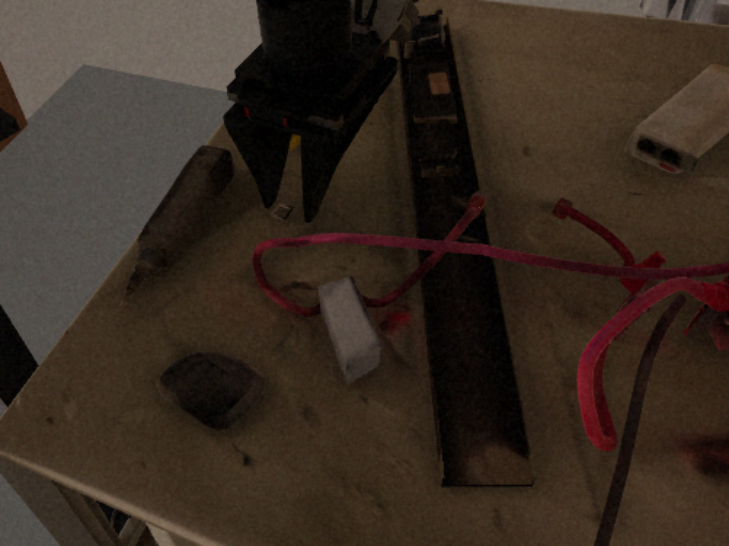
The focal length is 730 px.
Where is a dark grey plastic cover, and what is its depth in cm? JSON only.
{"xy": [236, 383], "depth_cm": 42.2}
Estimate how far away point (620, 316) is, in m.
0.339
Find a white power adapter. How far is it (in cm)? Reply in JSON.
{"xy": [703, 128], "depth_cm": 49.1}
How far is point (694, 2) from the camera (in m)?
1.511
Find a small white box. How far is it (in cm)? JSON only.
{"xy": [354, 355], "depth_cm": 41.4}
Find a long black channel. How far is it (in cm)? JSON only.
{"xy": [459, 373], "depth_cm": 42.1}
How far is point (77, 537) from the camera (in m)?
0.495
